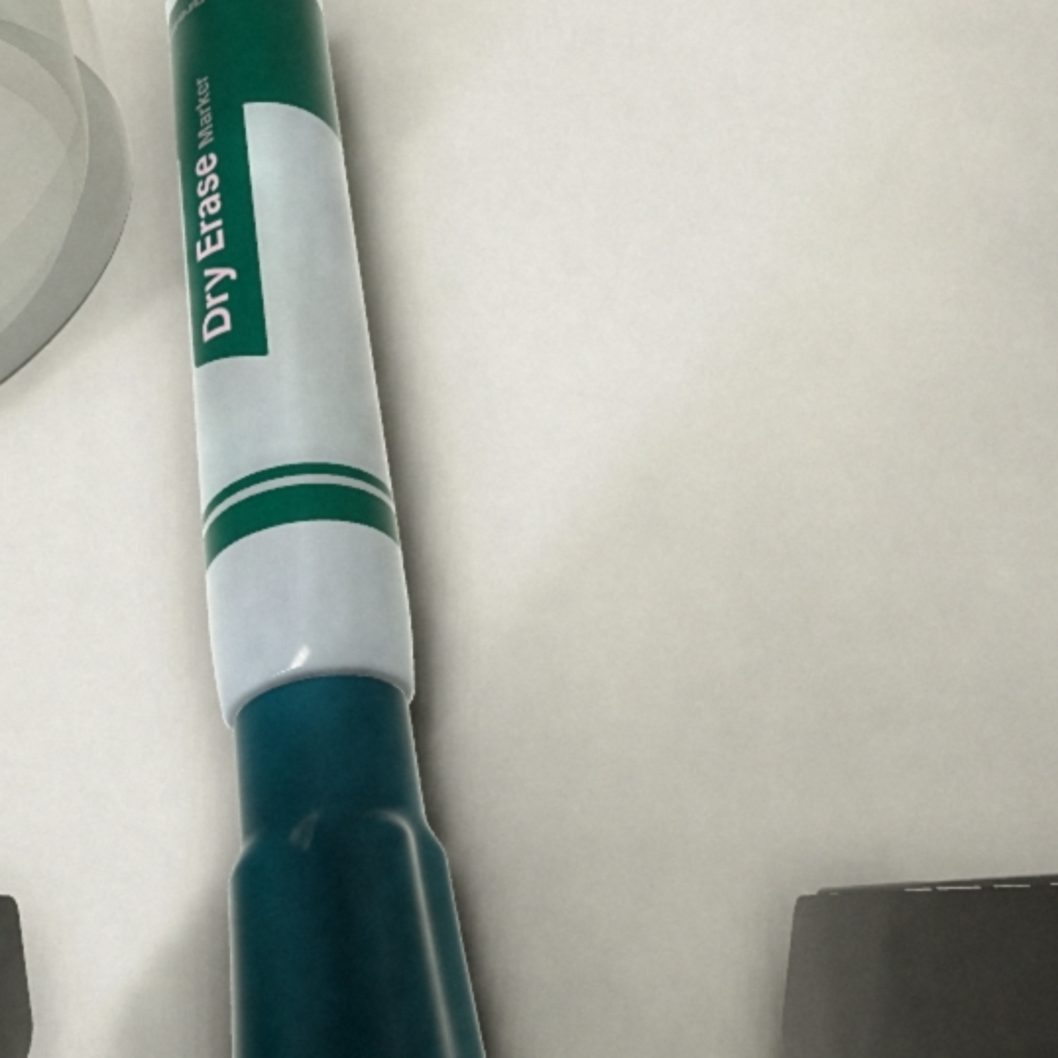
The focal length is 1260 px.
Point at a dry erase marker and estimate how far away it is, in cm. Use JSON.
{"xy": [244, 203], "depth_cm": 12.5}
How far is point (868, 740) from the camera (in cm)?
10.8
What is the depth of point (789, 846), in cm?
10.3
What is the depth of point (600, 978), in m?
0.10
